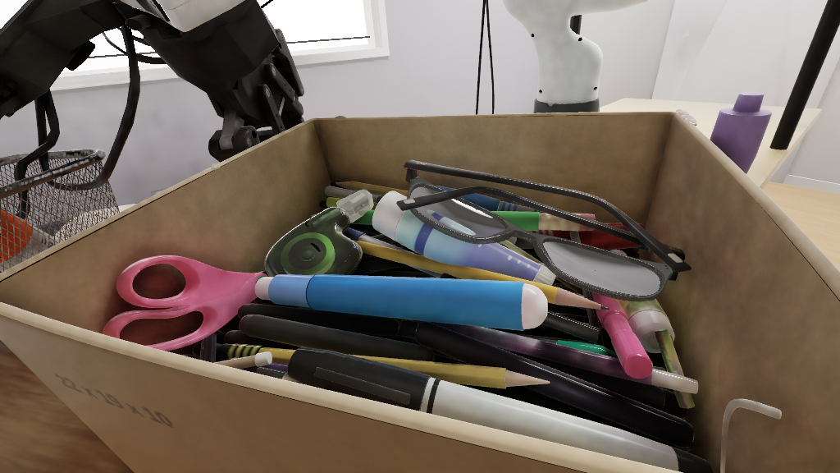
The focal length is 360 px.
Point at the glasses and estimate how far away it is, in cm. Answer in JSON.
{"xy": [636, 287], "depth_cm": 15.8}
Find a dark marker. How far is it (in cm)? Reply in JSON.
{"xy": [437, 337], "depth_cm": 14.3}
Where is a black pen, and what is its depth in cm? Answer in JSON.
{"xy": [588, 331], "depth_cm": 14.2}
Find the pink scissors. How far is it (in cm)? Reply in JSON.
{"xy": [207, 298], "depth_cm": 16.9}
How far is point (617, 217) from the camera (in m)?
0.15
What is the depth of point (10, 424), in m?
0.19
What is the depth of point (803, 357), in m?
0.08
